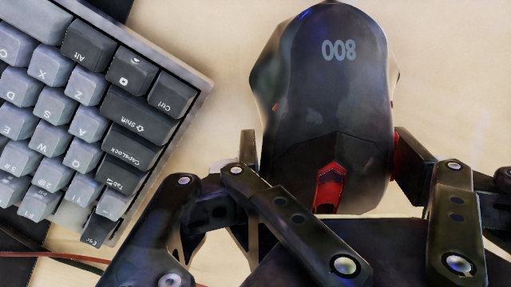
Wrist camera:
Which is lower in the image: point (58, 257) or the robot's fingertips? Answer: point (58, 257)
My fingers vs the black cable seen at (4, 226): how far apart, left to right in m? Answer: left 0.217
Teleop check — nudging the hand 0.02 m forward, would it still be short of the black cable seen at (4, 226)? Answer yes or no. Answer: yes
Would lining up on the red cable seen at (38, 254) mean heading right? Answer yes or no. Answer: no
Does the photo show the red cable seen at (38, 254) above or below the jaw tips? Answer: below
